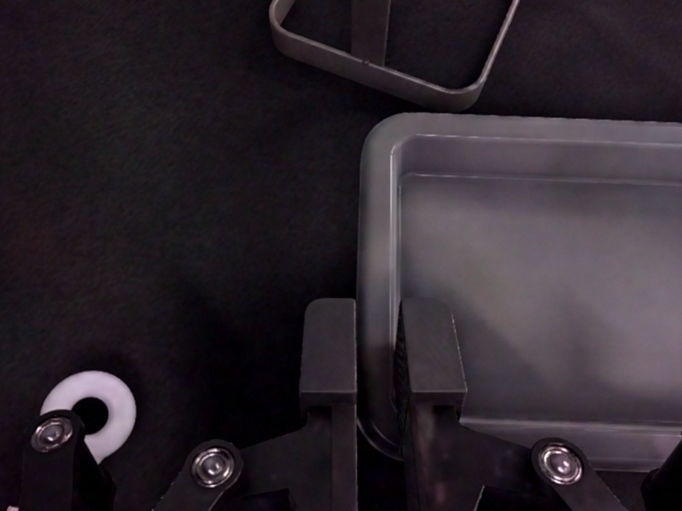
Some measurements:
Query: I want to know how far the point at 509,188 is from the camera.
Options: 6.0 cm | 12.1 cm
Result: 12.1 cm
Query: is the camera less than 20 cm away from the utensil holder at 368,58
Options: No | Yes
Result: Yes
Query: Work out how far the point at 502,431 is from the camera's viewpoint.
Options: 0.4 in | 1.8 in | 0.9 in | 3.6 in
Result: 3.6 in
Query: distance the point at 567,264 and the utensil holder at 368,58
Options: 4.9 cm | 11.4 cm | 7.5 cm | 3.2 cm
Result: 7.5 cm
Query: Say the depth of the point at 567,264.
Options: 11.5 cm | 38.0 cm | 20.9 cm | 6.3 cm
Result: 11.5 cm
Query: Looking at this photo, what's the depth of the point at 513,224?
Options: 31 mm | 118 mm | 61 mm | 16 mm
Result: 118 mm
